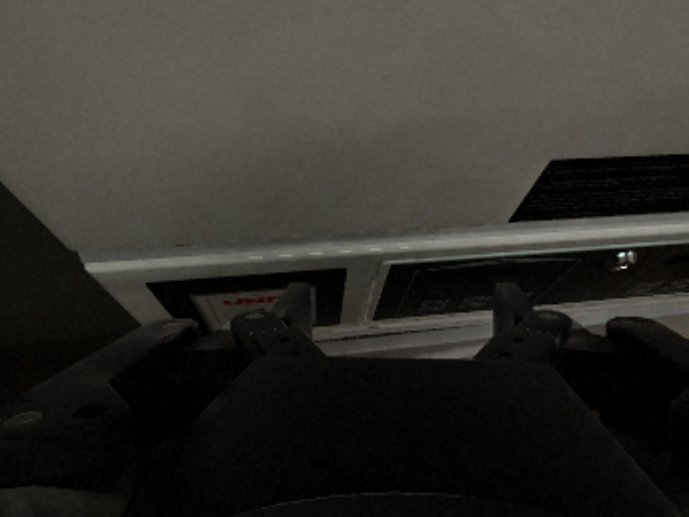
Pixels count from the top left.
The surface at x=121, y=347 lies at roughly 13.6 cm from the camera.
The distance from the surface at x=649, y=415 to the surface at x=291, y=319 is 9.4 cm.
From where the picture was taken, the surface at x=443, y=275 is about 40.3 cm away.
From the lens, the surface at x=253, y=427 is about 5.7 cm away.
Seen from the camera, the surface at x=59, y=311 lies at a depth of 113.0 cm.
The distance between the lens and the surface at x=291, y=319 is 16.4 cm.
